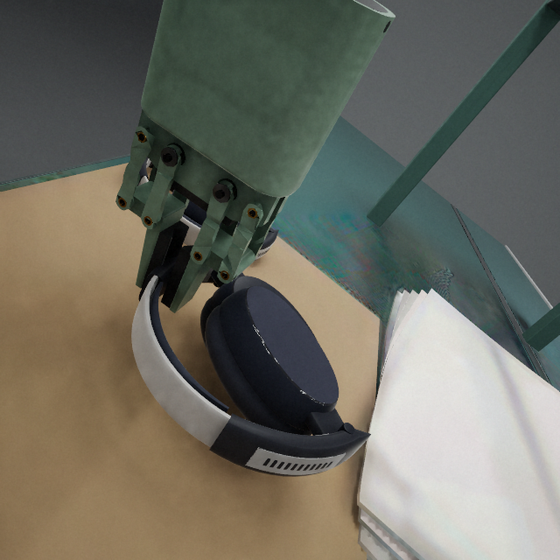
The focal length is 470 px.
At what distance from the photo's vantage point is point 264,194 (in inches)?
9.53

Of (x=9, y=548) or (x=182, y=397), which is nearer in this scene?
(x=9, y=548)

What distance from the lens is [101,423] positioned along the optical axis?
10.09 inches

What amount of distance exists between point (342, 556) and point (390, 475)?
0.08 m

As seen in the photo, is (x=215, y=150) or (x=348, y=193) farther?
(x=348, y=193)

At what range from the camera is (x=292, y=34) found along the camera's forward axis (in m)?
0.19

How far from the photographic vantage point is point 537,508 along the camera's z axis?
0.43 metres

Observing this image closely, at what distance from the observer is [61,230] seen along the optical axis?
361 mm

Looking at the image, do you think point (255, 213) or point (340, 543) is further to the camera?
point (340, 543)

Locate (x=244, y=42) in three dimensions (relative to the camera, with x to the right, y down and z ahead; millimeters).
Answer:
(-15, -102, 202)

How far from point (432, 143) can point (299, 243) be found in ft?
1.51

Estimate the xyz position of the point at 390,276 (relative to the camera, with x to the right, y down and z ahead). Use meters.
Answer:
(0.191, -0.007, 0.809)

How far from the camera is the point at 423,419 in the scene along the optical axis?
0.45 metres

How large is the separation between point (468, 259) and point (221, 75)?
4.424 feet

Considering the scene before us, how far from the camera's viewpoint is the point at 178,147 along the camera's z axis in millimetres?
259

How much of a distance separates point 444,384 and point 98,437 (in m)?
0.41

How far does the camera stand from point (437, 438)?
431 mm
